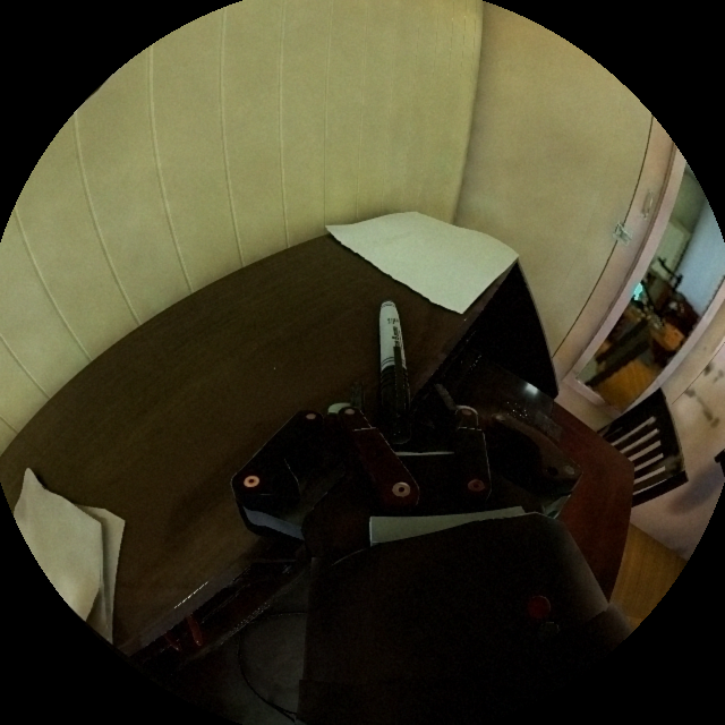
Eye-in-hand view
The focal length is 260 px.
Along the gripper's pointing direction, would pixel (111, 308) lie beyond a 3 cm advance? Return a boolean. True
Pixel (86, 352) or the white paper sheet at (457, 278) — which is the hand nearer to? white paper sheet at (457, 278)
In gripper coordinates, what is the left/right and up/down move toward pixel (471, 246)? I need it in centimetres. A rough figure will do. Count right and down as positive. (17, -14)
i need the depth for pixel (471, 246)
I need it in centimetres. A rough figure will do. 40
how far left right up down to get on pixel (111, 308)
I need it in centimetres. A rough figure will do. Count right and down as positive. (-31, -7)
